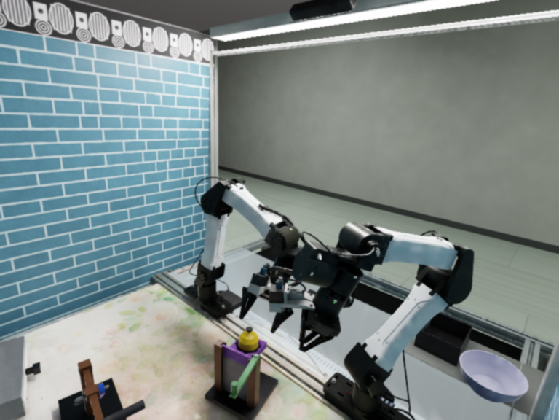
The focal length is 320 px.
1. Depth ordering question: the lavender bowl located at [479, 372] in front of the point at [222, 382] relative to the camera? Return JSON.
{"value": false}
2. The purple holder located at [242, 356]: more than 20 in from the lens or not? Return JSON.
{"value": true}
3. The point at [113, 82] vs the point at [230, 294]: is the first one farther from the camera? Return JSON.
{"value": false}
